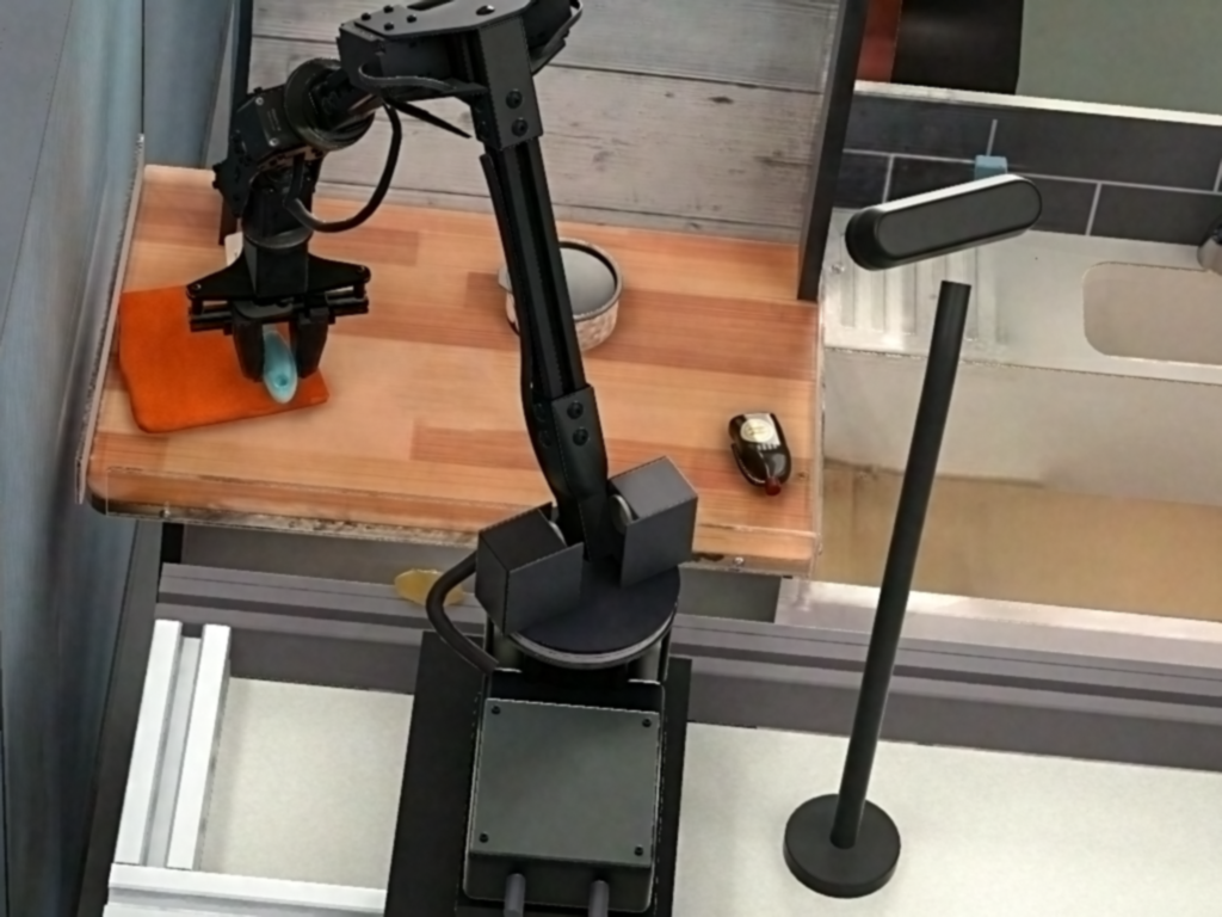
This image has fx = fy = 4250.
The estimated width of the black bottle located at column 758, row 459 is 0.1 ft.
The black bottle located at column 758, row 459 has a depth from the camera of 7.7 ft.
